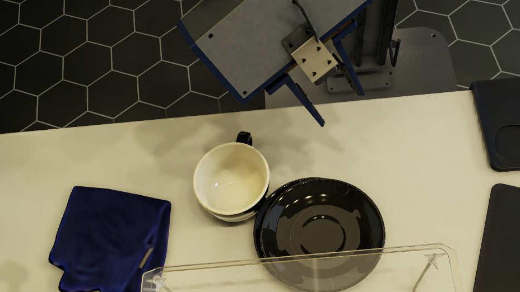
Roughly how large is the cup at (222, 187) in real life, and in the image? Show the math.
Real size ≈ 10.2 cm
Opposite edges: (199, 202), (266, 161)
Size in pixels = sqrt((266 - 199)^2 + (202 - 161)^2) = 79 px
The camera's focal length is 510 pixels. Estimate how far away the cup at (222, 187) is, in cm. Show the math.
Distance from the camera = focal length * real size / size in pixels = 510 * 10.2 / 79 = 65.8 cm
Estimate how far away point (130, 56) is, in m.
2.02
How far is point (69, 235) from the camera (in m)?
0.71
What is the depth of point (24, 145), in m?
0.80
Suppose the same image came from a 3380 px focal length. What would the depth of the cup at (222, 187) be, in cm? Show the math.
Distance from the camera = focal length * real size / size in pixels = 3380 * 10.2 / 79 = 436.4 cm
